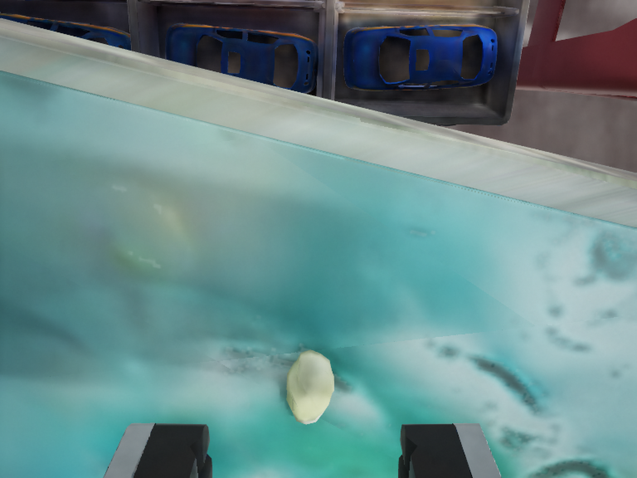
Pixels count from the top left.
**distance gripper fingertips→the point at (x=376, y=80)? Tell me briefly.**
Approximately 39.6 cm.

**vertical distance from gripper axis to the point at (x=255, y=21) (gripper frame)? Tell me briefly.**
Move 7.4 cm up.

**From the tips of the fingers, how far forward along the approach axis is the point at (x=377, y=80)? Tell me briefly.**
Around 39.1 cm to go.

**Which way and how far, horizontally and vertically, to line the fingers up with the point at (x=377, y=80)? Reply in plain English.**
5.2 cm to the right and 3.0 cm up in the tool frame.

**Which way should the end effector shift to line up with the point at (x=255, y=21), left or right? Tell me briefly.**
Left.

